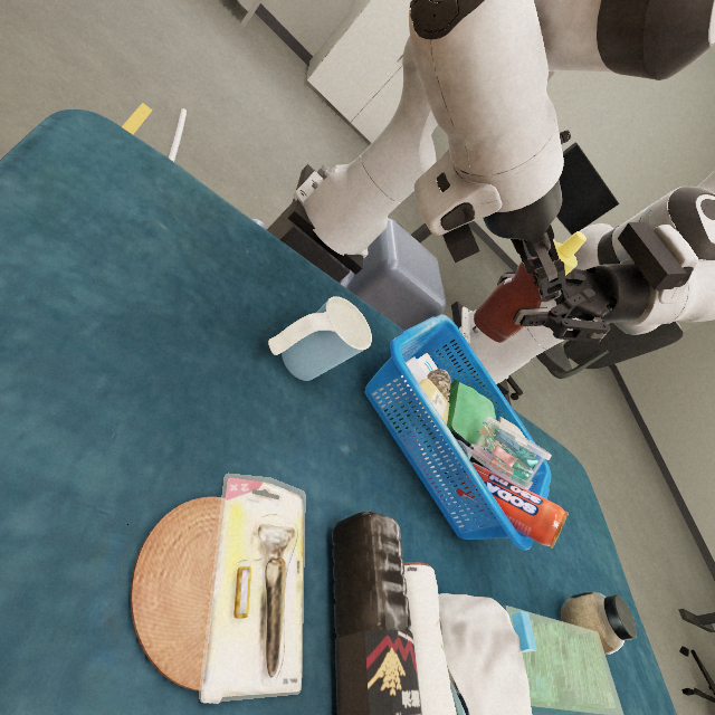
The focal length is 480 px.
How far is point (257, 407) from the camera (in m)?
0.580
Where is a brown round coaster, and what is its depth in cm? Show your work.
Pixel: (178, 623)
Opposite edges: (130, 585), (209, 594)
Size in the image = √((209 - 130)² + (594 - 585)²) = 80 px
Actual size ≈ 6.9 cm
Distance from the camera = focal length × actual size / size in the image = 480 × 6.9 / 80 = 41.4 cm
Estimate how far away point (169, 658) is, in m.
0.374
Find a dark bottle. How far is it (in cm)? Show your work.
Pixel: (368, 574)
Opposite edges: (334, 615), (409, 612)
Size in the image = √((409 - 334)² + (615 - 612)²) = 75 px
Actual size ≈ 7.8 cm
Distance from the camera = focal length × actual size / size in the image = 480 × 7.8 / 75 = 49.9 cm
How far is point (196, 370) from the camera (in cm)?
54.1
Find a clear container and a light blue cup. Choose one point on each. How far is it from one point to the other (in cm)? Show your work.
Clear container: at (521, 474), depth ≈ 66.4 cm
Light blue cup: at (304, 355), depth ≈ 62.7 cm
Gap in the image plane ≈ 33.7 cm
Depth gap = 66.4 - 62.7 = 3.7 cm
Straight-line distance = √(gap in the image plane² + depth gap²) = √(33.7² + 3.7²) = 33.9 cm
